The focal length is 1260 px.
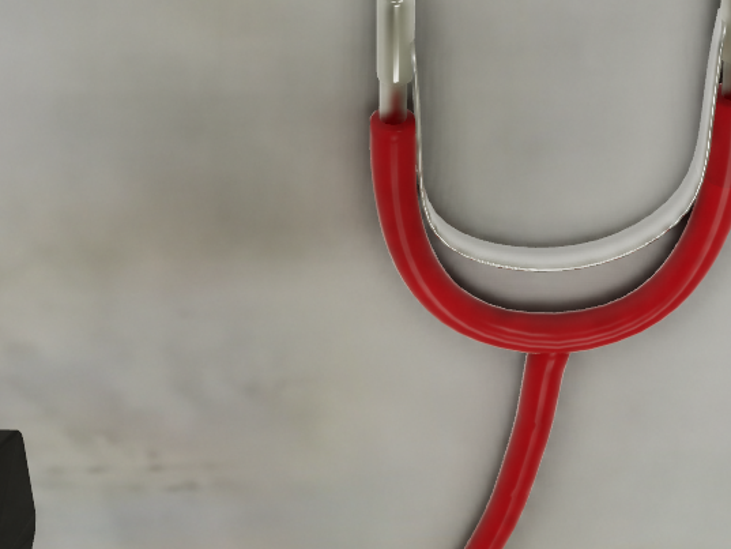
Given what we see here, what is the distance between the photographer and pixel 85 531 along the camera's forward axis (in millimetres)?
313

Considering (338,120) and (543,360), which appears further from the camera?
(543,360)

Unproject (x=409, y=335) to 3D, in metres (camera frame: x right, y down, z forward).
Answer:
(0.009, 0.013, 0.270)

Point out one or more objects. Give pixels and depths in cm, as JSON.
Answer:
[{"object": "stethoscope hose", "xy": [531, 446], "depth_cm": 28.1}, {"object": "red stethoscope", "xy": [392, 168], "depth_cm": 23.0}]

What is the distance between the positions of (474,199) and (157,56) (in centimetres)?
6.7

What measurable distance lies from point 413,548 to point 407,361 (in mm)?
67

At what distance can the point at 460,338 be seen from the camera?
27.1 cm

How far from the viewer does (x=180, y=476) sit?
30.0 centimetres

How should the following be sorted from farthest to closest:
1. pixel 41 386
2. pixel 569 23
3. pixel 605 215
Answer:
1. pixel 41 386
2. pixel 605 215
3. pixel 569 23

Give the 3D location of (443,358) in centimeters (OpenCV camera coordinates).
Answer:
(1.7, 1.8, 27.5)

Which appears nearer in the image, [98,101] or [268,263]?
[98,101]

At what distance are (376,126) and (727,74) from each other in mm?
62

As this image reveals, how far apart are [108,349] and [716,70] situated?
0.138 m

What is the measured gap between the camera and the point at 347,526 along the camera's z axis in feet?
1.029

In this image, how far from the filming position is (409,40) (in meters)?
0.215

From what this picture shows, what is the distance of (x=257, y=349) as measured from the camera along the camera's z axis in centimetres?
27.2

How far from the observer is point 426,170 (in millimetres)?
242

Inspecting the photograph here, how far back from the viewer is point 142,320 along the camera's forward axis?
26.6 centimetres
